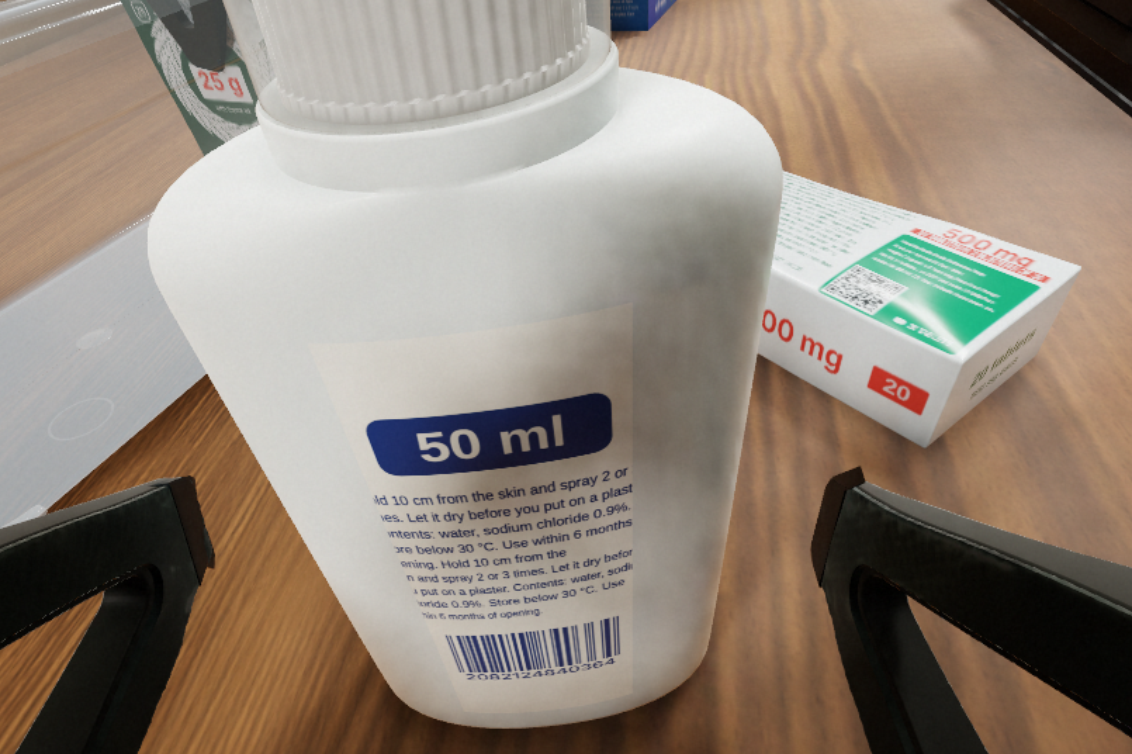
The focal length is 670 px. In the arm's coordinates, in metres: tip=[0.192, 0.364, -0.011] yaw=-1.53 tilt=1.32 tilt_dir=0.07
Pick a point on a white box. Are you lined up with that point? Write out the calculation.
White box: pixel (883, 352)
Going straight down, the gripper lands at: (537, 649)
Gap right in the image: about 0.080 m
Gap up in the image: about 0.056 m
Image right, in the arm's axes = (cos(yaw), sin(yaw)) = (cos(-1.53), sin(-1.53)) = (0.041, -0.999)
Image up, in the arm's axes = (-sin(yaw), cos(yaw)) = (0.999, 0.041)
Move = gap right * image right + gap up * image up = 0.080 * (0.041, -0.999) + 0.056 * (0.999, 0.041) = (0.059, -0.078) m
New position = tip + move = (0.192, 0.364) + (0.059, -0.078) = (0.251, 0.286) m
Distance to move = sqrt(0.059^2 + (-0.078)^2) = 0.098 m
Lined up (within 0.02 m)? 0.098 >= 0.02, so no
